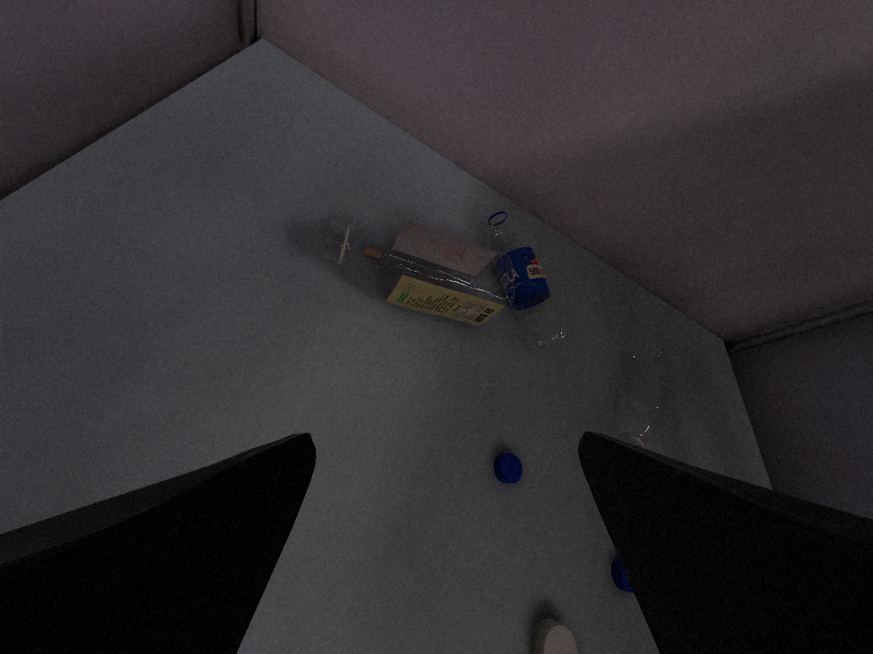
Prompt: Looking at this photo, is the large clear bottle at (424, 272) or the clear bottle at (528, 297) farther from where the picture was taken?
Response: clear bottle

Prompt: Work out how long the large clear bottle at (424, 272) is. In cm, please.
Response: 21

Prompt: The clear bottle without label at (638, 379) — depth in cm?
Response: 46

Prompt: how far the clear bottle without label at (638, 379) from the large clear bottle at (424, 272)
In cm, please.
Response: 36

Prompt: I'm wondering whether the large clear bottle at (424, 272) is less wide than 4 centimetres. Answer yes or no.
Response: no

